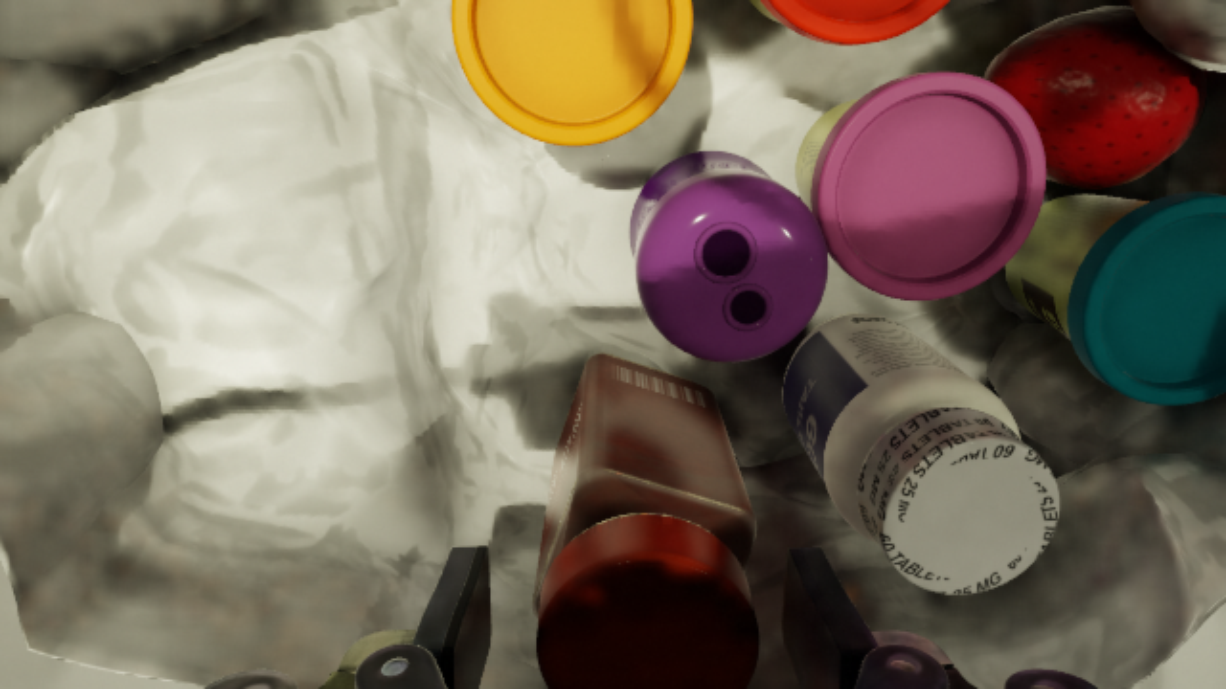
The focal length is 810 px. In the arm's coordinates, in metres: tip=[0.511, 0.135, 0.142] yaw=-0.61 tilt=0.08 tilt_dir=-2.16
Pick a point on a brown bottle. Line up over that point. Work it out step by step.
Brown bottle: pixel (615, 456)
Where the gripper would land: (627, 411)
Offset right in the picture ~ -0.005 m
Offset up in the picture ~ 0.019 m (measured parallel to the ground, though from here the point appears below the landing spot)
Picture right, in the arm's axes = (cos(yaw), sin(yaw)) = (cos(-0.61), sin(-0.61)) = (0.820, -0.573)
Picture up, in the arm's axes = (-sin(yaw), cos(yaw)) = (0.573, 0.820)
Move = offset right * picture right + offset up * picture up = -0.005 * (0.820, -0.573) + 0.019 * (0.573, 0.820) = (0.007, 0.018) m
New position = tip + move = (0.511, 0.135) + (0.007, 0.018) = (0.518, 0.153) m
Length of the move = sqrt(0.007**2 + 0.018**2) = 0.019 m
Lined up before the move (within 0.02 m)? 0.019 < 0.02, so yes
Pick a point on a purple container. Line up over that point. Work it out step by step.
Purple container: pixel (715, 266)
Where the gripper would land: (627, 411)
Offset right in the picture ~ 0.018 m
Offset up in the picture ~ 0.060 m
Picture right, in the arm's axes = (cos(yaw), sin(yaw)) = (cos(-0.61), sin(-0.61)) = (0.820, -0.573)
Picture up, in the arm's axes = (-sin(yaw), cos(yaw)) = (0.573, 0.820)
Move = offset right * picture right + offset up * picture up = 0.018 * (0.820, -0.573) + 0.060 * (0.573, 0.820) = (0.049, 0.039) m
New position = tip + move = (0.511, 0.135) + (0.049, 0.039) = (0.560, 0.174) m
Length of the move = sqrt(0.049**2 + 0.039**2) = 0.063 m
Lined up before the move (within 0.02 m)? 0.063 >= 0.02, so no
